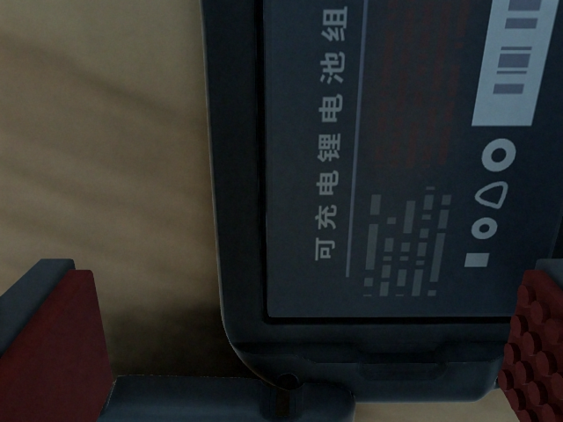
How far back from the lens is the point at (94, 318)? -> 6.9 centimetres
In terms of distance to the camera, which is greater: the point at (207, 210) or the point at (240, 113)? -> the point at (207, 210)
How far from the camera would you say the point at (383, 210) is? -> 8.4 centimetres
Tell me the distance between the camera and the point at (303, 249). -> 8.7 centimetres
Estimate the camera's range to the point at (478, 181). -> 8.1 centimetres
